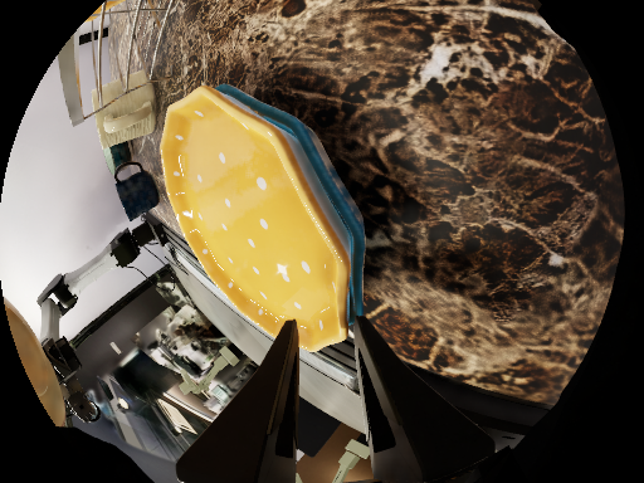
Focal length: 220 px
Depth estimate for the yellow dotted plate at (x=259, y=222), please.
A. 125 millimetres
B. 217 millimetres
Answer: A
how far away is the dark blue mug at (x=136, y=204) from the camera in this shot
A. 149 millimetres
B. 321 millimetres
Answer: B
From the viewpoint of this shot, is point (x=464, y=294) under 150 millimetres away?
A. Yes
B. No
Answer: A
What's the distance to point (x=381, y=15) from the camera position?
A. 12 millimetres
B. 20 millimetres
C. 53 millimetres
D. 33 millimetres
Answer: C
